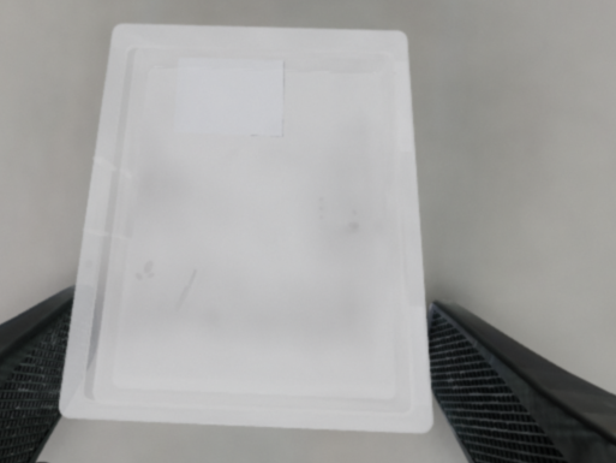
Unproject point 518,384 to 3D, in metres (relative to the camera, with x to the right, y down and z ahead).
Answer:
(0.039, 0.028, 0.090)

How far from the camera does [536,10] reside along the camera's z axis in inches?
6.06

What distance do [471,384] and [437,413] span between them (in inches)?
1.28

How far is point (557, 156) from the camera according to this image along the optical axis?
0.484 feet

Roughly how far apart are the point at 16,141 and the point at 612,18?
0.226 metres

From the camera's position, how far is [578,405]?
8.0 cm

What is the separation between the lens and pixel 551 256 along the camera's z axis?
14.3 cm

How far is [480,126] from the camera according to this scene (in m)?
0.145

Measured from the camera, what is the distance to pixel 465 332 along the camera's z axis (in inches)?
4.19

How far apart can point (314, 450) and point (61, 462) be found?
73 millimetres

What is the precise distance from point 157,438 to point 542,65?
0.181 m

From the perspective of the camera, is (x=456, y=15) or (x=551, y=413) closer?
(x=551, y=413)

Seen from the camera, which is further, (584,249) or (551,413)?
(584,249)

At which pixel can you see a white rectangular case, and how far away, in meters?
(280,159), 0.106 meters

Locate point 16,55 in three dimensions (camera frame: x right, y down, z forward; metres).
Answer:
(-0.110, -0.066, 0.124)

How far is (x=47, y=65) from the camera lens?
126 millimetres

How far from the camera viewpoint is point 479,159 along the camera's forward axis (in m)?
0.144
